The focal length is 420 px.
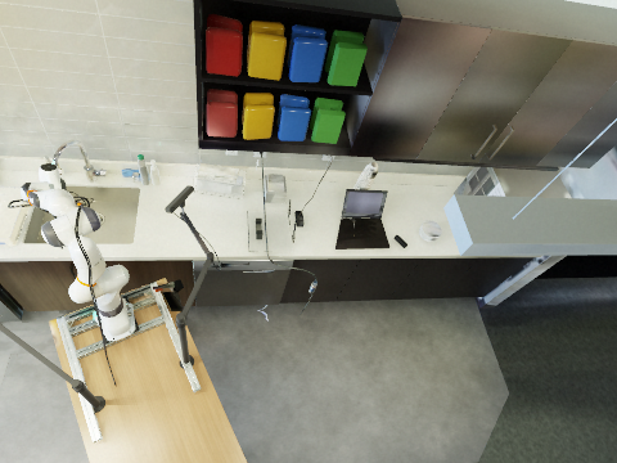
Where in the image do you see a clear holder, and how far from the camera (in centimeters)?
[216, 175], 250.6 centimeters

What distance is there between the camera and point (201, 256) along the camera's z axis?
7.776 ft

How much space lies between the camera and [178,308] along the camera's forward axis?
2.285 metres

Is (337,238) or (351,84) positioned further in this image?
(337,238)

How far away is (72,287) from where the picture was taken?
183.8 centimetres

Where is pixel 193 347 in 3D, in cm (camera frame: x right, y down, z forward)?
(-61.2, 61.9, 221.3)

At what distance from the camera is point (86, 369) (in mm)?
2056

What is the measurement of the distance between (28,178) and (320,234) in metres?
1.751

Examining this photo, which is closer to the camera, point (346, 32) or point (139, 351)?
point (346, 32)

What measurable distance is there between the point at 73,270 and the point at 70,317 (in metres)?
0.342

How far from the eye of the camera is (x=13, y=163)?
7.868ft

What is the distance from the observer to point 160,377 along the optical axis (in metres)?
2.101

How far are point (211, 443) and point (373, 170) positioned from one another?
1694 millimetres

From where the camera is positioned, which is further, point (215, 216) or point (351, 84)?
point (215, 216)

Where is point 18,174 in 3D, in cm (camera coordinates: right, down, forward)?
(-169.4, -33.5, 243.3)

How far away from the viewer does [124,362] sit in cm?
210.8

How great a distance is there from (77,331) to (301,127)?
59.89 inches

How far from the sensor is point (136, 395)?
2036 millimetres

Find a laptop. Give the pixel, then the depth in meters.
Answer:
(368, 208), 2.693 meters
